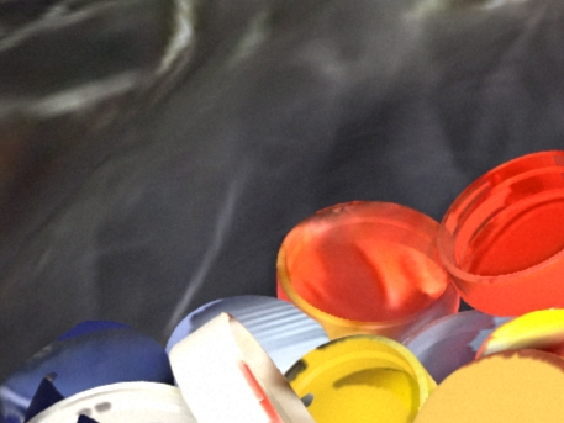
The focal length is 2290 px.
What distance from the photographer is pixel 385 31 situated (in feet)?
1.062

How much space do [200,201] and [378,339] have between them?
1.45 inches

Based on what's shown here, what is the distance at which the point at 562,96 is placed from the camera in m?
0.355

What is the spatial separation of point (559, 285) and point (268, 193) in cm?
4.7

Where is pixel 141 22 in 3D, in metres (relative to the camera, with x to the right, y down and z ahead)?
(-0.018, -0.025, 0.302)

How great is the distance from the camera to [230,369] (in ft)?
0.934

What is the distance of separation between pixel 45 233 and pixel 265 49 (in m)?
0.039

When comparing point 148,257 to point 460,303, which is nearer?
point 148,257

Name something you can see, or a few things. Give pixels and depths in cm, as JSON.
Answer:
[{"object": "red cap", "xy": [514, 236], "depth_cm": 34.3}]

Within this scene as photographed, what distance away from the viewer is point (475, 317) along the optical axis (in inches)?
13.18

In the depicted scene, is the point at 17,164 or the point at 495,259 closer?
the point at 17,164

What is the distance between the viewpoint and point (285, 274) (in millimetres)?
340

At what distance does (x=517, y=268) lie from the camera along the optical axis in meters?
0.337

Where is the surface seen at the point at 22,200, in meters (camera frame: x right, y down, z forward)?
(-0.034, -0.001, 0.300)

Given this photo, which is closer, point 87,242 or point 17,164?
point 17,164

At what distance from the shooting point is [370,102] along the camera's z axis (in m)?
0.335

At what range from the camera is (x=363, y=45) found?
325mm

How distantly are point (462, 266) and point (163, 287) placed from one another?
0.045m
